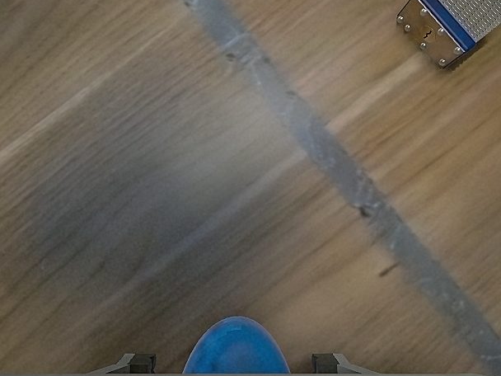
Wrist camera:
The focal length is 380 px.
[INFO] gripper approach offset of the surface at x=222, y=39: 2.3 centimeters
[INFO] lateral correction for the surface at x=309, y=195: right: 4.4 centimeters
